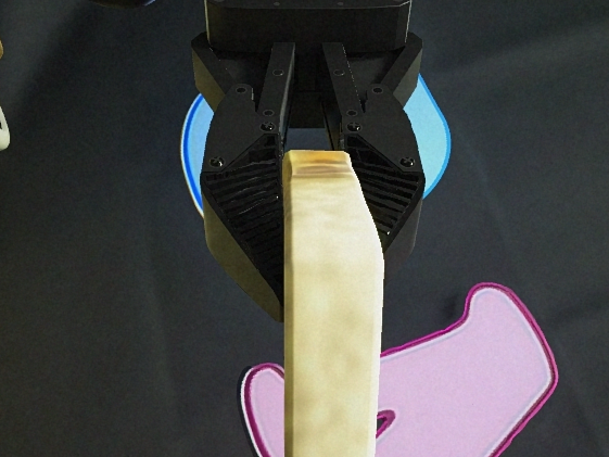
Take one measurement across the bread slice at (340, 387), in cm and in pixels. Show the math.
Actual size ~ 1.8 cm
Edge pixels: (284, 387), (378, 387)
Apparent size = 378 - 284 = 94 px
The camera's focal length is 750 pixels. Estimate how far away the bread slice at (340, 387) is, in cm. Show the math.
Distance from the camera = focal length * actual size / apparent size = 750 * 1.8 / 94 = 14.4 cm
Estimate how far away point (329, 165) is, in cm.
19.4
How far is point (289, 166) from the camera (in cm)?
19.8
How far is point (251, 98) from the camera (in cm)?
26.3
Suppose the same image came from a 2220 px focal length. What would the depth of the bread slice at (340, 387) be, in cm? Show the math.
Distance from the camera = focal length * actual size / apparent size = 2220 * 1.8 / 94 = 42.5 cm
